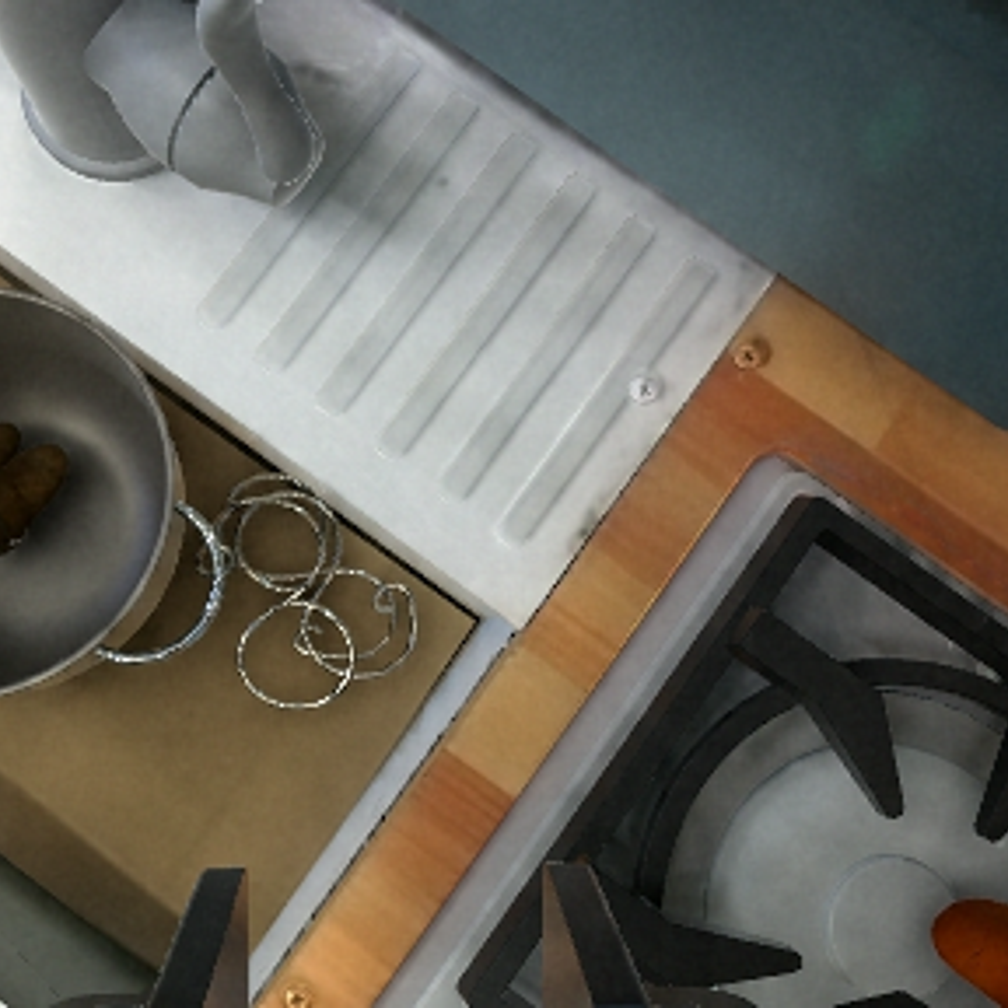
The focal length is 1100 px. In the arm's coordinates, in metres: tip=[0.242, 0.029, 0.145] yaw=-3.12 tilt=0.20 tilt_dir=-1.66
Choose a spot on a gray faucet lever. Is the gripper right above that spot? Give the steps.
Gray faucet lever: pixel (239, 89)
Where the gripper would land: (378, 749)
Offset right in the picture ≈ -0.027 m
Offset up in the picture ≈ 0.137 m
Picture right, in the arm's axes = (cos(yaw), sin(yaw)) = (cos(-3.12), sin(-3.12)) = (-1.000, -0.022)
Picture up, in the arm's axes = (-sin(yaw), cos(yaw)) = (0.022, -1.000)
Move = offset right × picture right + offset up × picture up = -0.027 × (-1.000, -0.022) + 0.137 × (0.022, -1.000) = (0.030, -0.136) m
Goal = tip + move = (0.242, 0.029) + (0.030, -0.136) = (0.272, -0.107) m
Length of the move = √(0.030² + (-0.136)²) = 0.139 m
Lined up (within 0.02 m)? 0.139 ≥ 0.02, so no
